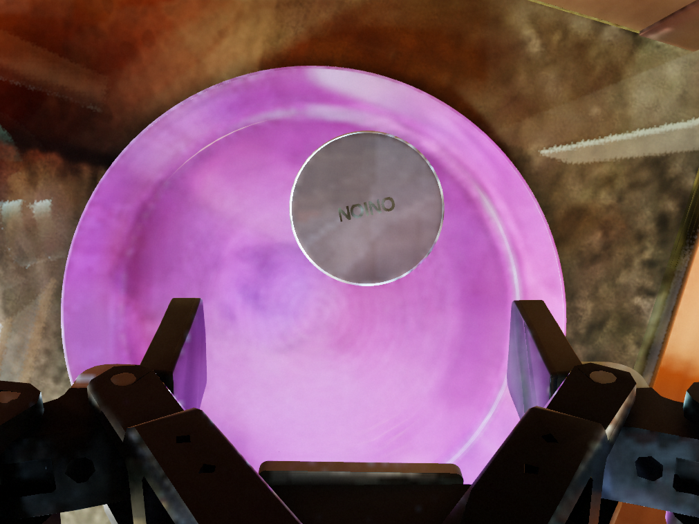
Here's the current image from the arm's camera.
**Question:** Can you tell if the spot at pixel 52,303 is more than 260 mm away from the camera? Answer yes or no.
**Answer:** yes

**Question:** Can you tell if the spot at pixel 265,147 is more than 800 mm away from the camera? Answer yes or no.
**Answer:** no

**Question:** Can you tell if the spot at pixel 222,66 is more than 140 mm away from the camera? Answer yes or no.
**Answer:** yes

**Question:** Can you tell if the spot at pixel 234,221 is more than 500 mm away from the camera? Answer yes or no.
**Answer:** no

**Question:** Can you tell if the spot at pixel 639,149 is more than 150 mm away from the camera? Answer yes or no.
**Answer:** yes

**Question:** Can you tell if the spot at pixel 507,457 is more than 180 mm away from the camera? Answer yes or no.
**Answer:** no

